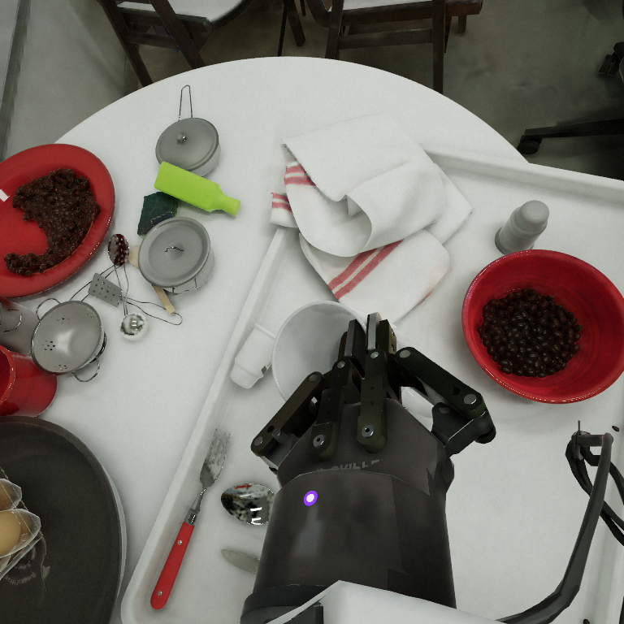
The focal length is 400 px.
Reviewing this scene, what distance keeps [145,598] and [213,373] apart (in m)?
0.246

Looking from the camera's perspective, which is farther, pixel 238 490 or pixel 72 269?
pixel 72 269

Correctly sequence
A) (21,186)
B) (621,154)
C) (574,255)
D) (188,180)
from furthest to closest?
(621,154)
(21,186)
(188,180)
(574,255)

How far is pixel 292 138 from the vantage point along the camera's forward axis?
50.0 cm

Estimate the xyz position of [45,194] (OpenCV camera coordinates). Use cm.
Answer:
(-41.0, -18.0, 60.8)

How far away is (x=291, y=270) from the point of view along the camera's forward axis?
20.52 inches

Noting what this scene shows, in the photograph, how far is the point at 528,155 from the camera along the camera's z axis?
133.7cm

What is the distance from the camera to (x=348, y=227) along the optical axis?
1.575 ft

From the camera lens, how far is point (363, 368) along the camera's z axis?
0.248 meters

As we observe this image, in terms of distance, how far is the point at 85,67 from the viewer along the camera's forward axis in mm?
1336

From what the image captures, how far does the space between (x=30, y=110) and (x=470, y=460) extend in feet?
4.287

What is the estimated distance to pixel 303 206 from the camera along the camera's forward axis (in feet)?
1.579

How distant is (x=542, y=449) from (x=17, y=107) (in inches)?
52.37

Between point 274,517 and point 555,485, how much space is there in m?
0.377

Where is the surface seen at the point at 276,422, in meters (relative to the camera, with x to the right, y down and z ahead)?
(-0.020, 0.063, 0.226)

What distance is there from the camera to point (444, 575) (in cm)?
13.6

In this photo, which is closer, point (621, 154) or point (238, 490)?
point (238, 490)

